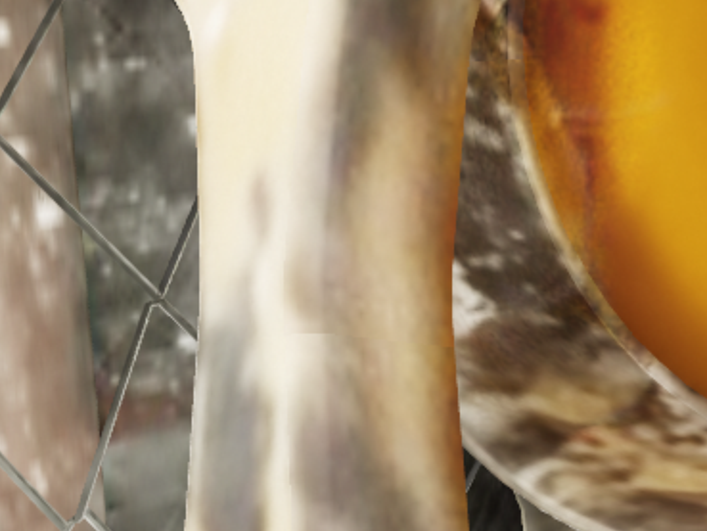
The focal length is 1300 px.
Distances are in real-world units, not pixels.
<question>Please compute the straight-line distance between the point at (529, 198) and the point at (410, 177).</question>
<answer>Roughly 232 millimetres in a straight line.</answer>
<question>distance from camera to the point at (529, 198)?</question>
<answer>Somewhere near 337 millimetres.</answer>
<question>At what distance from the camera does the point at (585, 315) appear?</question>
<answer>The point at (585, 315) sits about 325 millimetres away.</answer>
